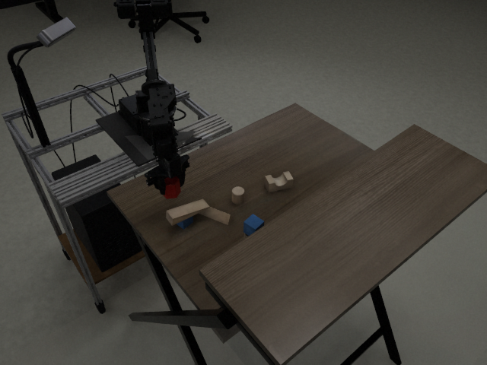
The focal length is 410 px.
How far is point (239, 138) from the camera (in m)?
1.140
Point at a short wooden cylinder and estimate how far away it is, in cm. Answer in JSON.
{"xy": [235, 191], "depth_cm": 94.6}
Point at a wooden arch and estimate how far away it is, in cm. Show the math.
Pixel: (271, 182)
Edge pixels: (264, 184), (293, 178)
Span in the image = sqrt((293 - 264)^2 + (184 - 178)^2) = 30 px
Actual span: about 7.2 cm
Depth = focal length * actual span / span in the image = 410 * 7.2 / 30 = 98.4 cm
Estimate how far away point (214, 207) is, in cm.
95.1
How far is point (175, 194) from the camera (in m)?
0.881
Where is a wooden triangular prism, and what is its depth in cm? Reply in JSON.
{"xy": [212, 214], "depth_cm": 92.2}
